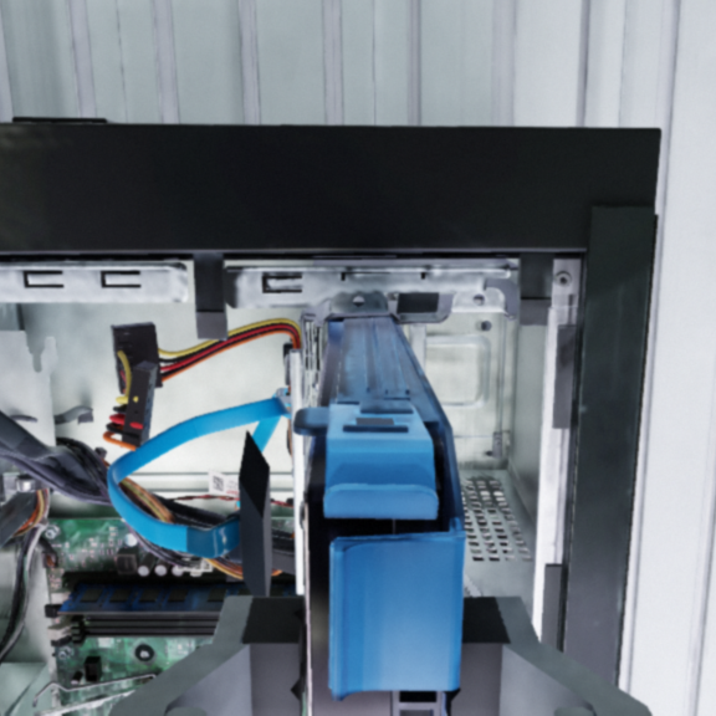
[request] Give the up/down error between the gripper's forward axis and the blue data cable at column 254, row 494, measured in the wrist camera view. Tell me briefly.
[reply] That's 4 mm up, gripper frame.
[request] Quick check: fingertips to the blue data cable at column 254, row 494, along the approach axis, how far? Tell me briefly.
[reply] Around 52 mm forward.
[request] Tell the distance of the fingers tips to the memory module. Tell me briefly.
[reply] 280 mm in a straight line.
